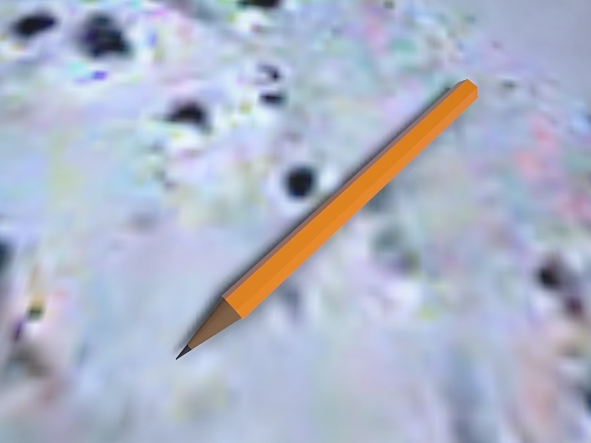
Estimate depth: the point at (457, 103). Measure in inches. No need to be exact. Digits only.
Answer:
5
If I'm looking through this camera, how far away is the orange pencil at pixel (257, 283), in inches? No need to be exact. Digits only.
Answer:
4
Where along the depth axis is the point at (395, 170), counting from the camera, in inches? No need to be exact. Digits only.
Answer:
5
